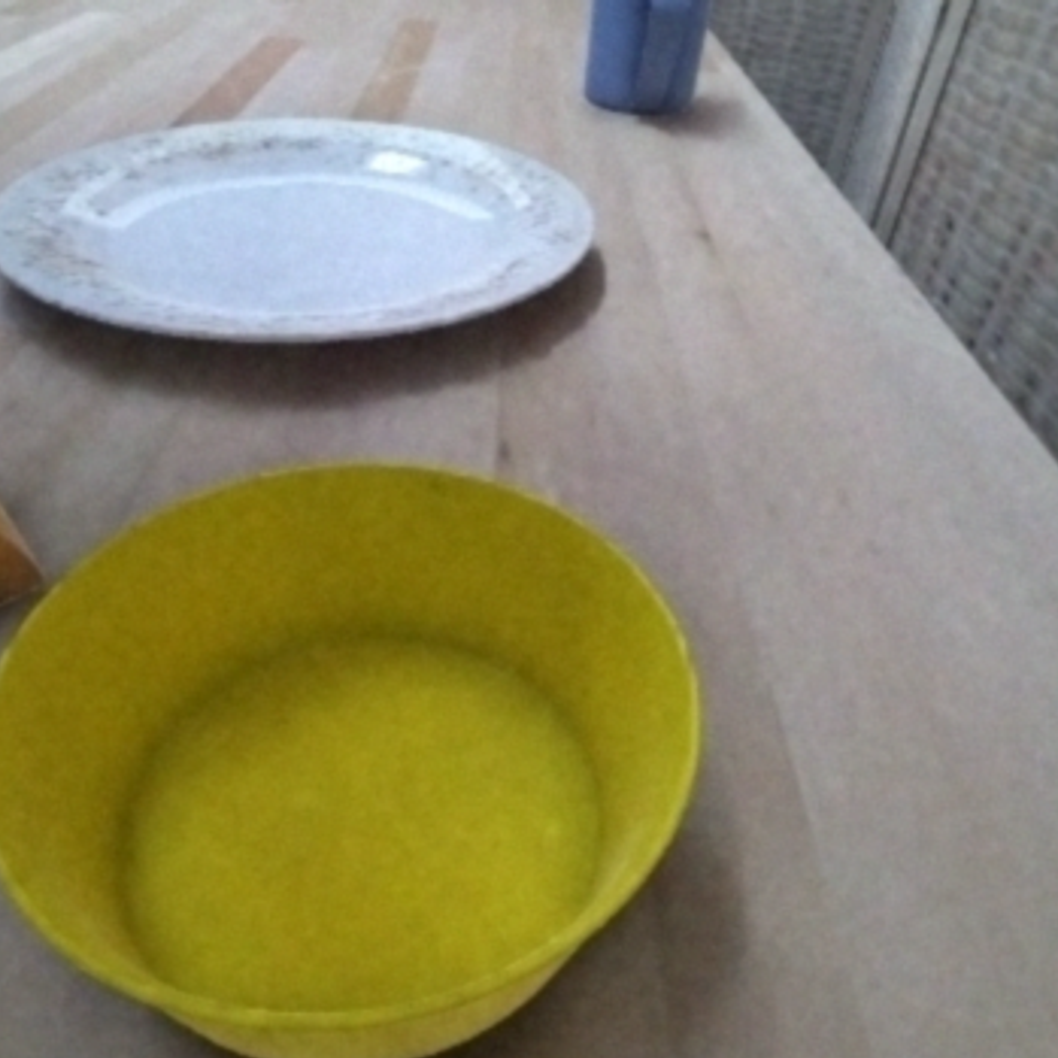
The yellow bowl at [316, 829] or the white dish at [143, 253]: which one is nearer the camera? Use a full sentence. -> Of the yellow bowl at [316, 829] and the white dish at [143, 253], the shallower in depth is the yellow bowl.
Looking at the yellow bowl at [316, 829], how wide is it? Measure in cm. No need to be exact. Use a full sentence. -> A grasp on the yellow bowl at [316, 829] requires a jaw opening of about 12 cm.
